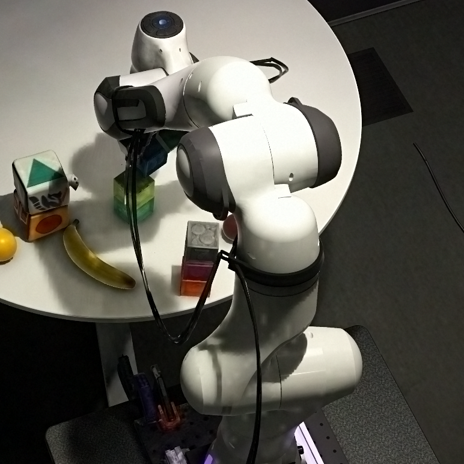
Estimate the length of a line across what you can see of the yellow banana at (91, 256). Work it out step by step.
True span ≈ 15.3 cm
Endpoints: (65, 229), (120, 287)
Apparent span = √((120 − 65)² + (287 − 229)²) = 80 px
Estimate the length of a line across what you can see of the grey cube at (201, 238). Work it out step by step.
True span ≈ 7.4 cm
Endpoints: (200, 263), (203, 221)
Apparent span = √((203 − 200)² + (263 − 221)²) = 42 px
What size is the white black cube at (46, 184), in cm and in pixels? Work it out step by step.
True span ≈ 10.3 cm
Endpoints: (38, 153), (53, 207)
Apparent span = √((53 − 38)² + (207 − 153)²) = 56 px
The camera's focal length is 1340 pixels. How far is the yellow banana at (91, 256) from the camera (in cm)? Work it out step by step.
Depth = focal length × true span / apparent span = 1340 × 15.3 / 80 = 256.3 cm
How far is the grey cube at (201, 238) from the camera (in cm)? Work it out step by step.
Depth = focal length × true span / apparent span = 1340 × 7.4 / 42 = 236.1 cm
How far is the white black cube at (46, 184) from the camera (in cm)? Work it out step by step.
Depth = focal length × true span / apparent span = 1340 × 10.3 / 56 = 246.5 cm
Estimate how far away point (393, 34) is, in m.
3.75
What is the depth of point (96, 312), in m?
2.39
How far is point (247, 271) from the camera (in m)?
1.72
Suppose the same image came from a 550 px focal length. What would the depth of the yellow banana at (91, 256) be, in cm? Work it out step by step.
Depth = focal length × true span / apparent span = 550 × 15.3 / 80 = 105.2 cm
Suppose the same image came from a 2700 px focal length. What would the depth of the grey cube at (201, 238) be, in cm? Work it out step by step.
Depth = focal length × true span / apparent span = 2700 × 7.4 / 42 = 475.7 cm
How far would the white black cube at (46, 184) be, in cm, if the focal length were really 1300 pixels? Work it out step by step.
Depth = focal length × true span / apparent span = 1300 × 10.3 / 56 = 239.1 cm
